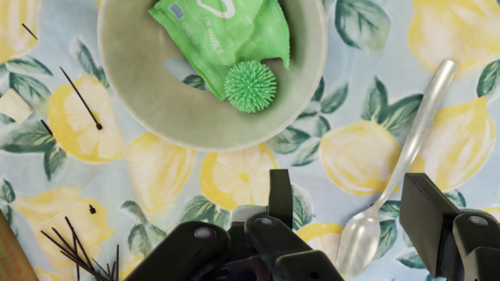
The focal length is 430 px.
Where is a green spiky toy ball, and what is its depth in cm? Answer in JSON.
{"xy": [250, 82], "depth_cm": 30.7}
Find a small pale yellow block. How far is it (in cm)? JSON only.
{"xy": [17, 110], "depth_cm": 35.5}
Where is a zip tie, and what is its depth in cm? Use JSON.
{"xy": [60, 246], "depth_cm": 40.0}
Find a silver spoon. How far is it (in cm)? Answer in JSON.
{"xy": [359, 256], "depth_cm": 40.0}
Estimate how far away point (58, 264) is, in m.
0.41
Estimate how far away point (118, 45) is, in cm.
29.3
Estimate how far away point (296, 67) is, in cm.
31.4
